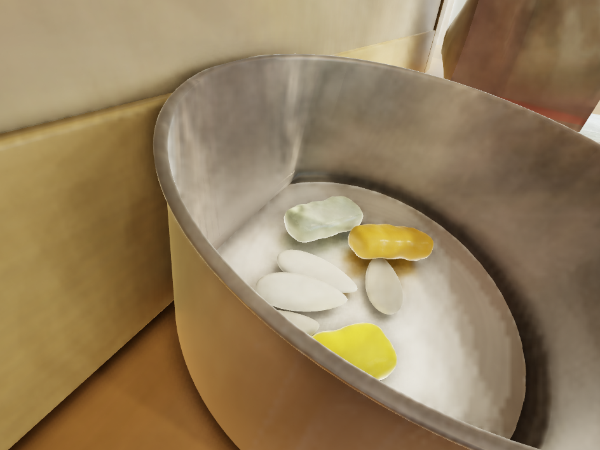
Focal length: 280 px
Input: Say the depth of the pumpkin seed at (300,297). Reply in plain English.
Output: Roughly 6.3 cm.
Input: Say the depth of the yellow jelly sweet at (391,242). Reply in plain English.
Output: Roughly 7.2 cm.
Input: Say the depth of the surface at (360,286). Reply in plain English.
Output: Roughly 7.3 cm.
